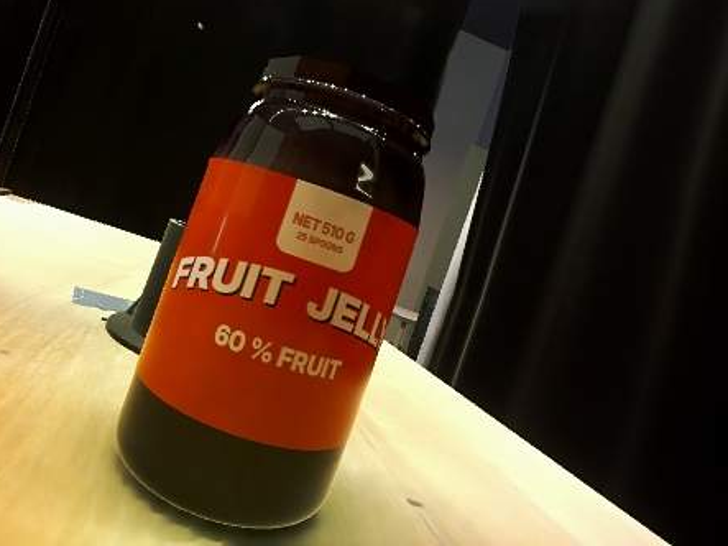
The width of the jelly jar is 66 millimetres.
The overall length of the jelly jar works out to 125 millimetres.
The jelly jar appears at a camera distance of 132 millimetres.
